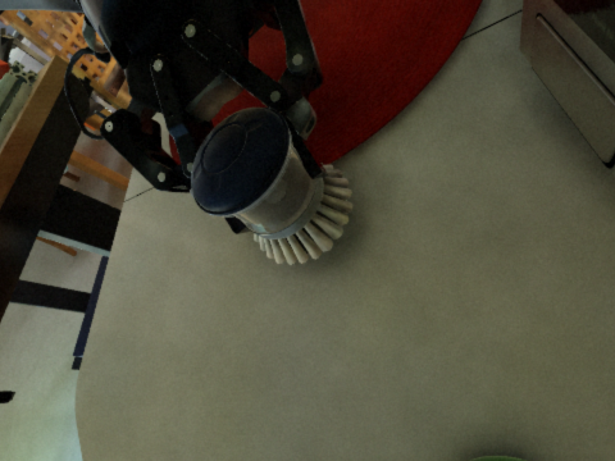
the scrub brush at (231,170)/the spot at (30,85) farther from lens: The spot at (30,85).
estimated depth of the spot at (572,427): 11.9 centimetres.
camera depth of the spot at (224,327): 21.9 centimetres.
camera range to the spot at (55,50): 132.6 centimetres.
measured depth of the spot at (613,8): 8.9 centimetres.
